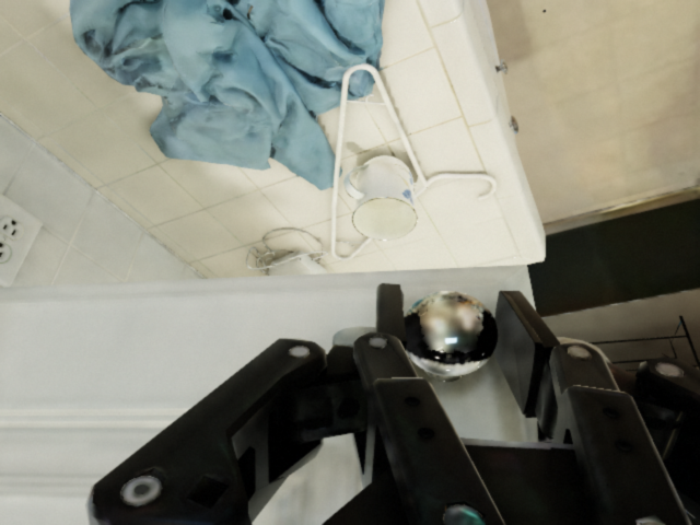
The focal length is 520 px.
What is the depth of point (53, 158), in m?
0.794
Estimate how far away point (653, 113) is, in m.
1.768
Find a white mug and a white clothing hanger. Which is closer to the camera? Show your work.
White mug: at (380, 191), depth ~ 69.9 cm
White clothing hanger: at (421, 183), depth ~ 79.2 cm
Compare the depths: 69.9 < 79.2
Closer to the camera: white mug
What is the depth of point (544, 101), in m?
1.747
